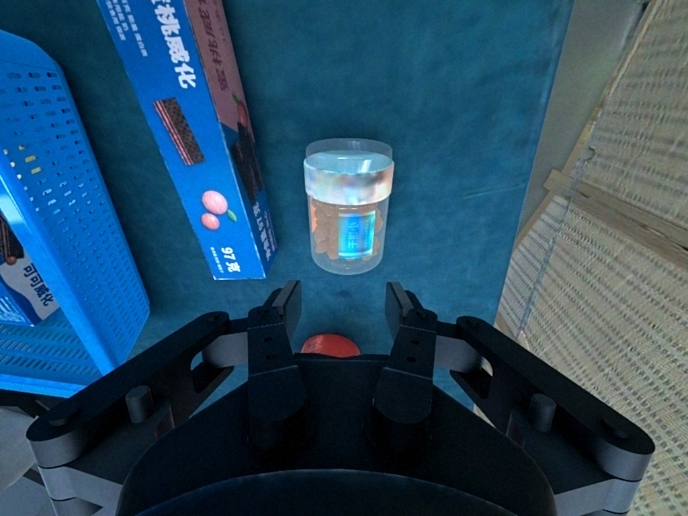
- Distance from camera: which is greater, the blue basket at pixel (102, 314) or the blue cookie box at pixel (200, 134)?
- I think the blue basket.
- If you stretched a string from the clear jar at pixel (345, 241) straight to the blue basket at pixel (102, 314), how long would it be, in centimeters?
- Close to 24.8 cm.
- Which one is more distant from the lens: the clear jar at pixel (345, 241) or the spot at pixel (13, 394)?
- The spot at pixel (13, 394), by depth.
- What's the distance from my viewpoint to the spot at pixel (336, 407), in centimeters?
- About 6.5 cm.
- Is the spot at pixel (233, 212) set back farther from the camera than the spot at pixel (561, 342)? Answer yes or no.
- no
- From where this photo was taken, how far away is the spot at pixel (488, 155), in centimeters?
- I'd say 22.4 cm.
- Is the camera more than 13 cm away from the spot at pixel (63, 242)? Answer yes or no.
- yes
